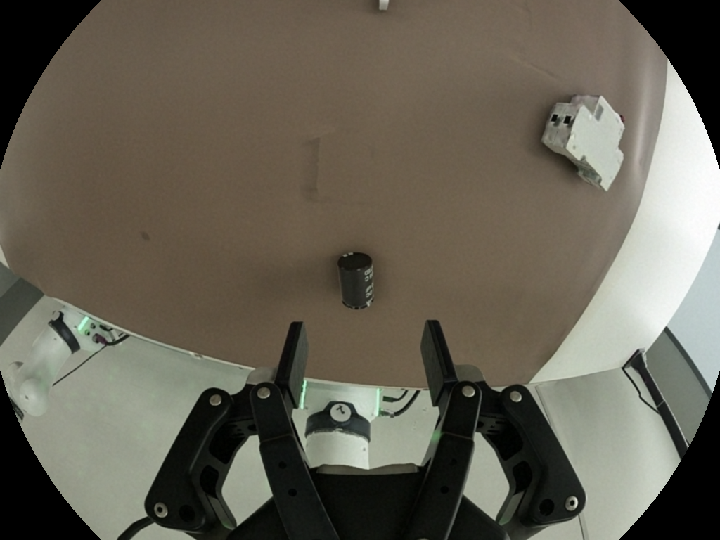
Distance the end effector must still advance to draw even with the white circuit breaker at pixel <593, 140>?

0.068 m from the fingertips.

Are the gripper fingertips closer than 0.4 m to the spot at pixel <500, 216>?

yep

How big is the sideways gap from the hand to the white circuit breaker at pixel <593, 140>, and which way?

Probably 0.186 m right.

Report the horizontal and vertical correction that brings the gripper in line with the spot at pixel <327, 23>.

I'd say 0.026 m left and 0.182 m up.

Left or right of the gripper: the spot at pixel <319, 293>?

Left!

left/right distance from the fingertips to the black cylindrical capacitor at pixel <355, 291>

0.006 m left or so.

